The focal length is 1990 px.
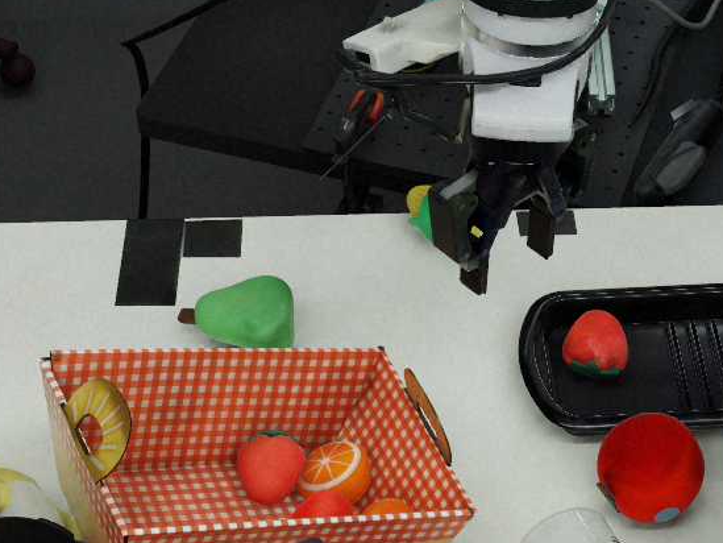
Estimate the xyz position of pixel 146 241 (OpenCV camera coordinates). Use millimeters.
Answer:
(-184, -25, 1733)

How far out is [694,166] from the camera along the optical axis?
5.939 ft

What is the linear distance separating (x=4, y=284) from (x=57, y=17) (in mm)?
1620

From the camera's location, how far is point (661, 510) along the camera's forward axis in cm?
145.4

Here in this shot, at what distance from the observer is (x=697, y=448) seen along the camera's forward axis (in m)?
1.462

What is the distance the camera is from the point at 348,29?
203.3 centimetres

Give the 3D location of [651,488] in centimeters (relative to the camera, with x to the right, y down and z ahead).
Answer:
(21.1, 15.8, 144.3)

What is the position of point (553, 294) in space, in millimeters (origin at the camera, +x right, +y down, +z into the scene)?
(158, 19, 1628)

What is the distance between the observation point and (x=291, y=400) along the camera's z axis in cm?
148.8

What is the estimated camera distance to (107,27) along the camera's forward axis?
323.4 cm

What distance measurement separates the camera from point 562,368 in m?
1.609

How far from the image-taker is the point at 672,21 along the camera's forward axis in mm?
2011

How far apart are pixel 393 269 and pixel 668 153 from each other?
30.6 centimetres

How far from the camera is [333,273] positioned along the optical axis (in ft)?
5.573
